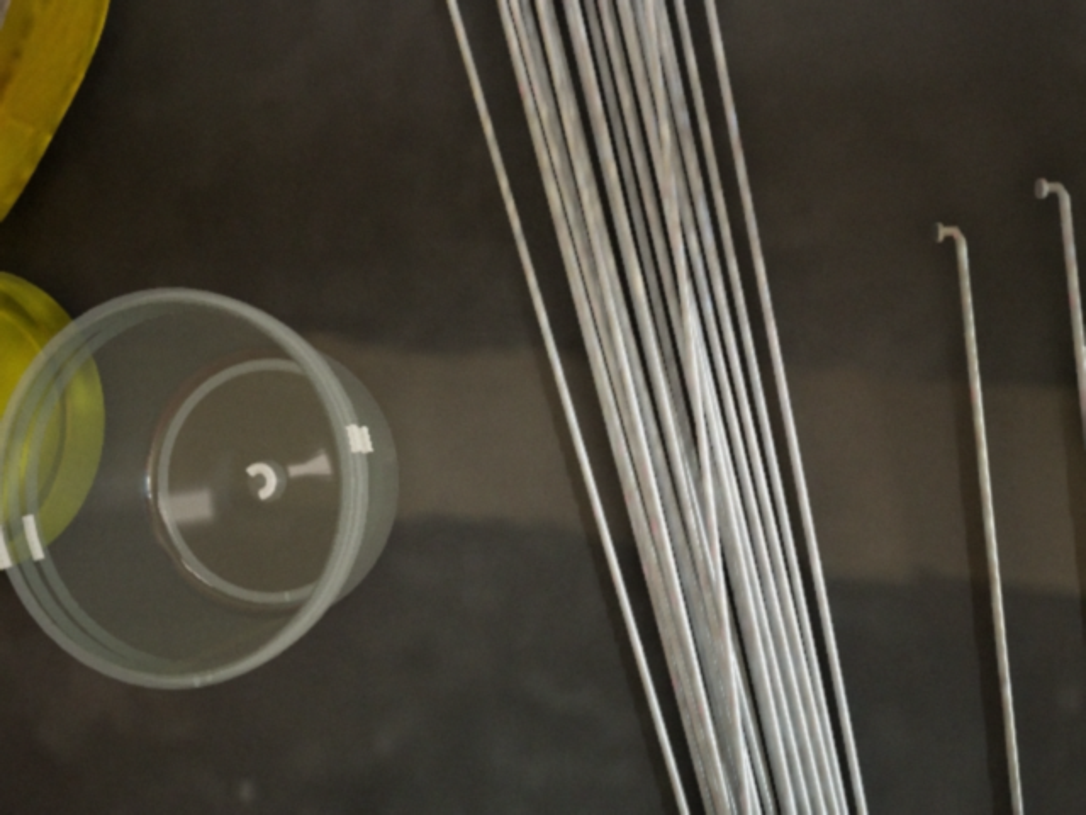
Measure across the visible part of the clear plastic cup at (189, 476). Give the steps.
Physical size ~ 8.0 cm
Endpoints: (40, 626), (316, 349)
Size in the image = sqrt((316 - 40)**2 + (626 - 349)**2) = 391 px
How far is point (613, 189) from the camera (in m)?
0.273
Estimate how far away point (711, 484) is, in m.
0.265
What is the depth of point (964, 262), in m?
0.260
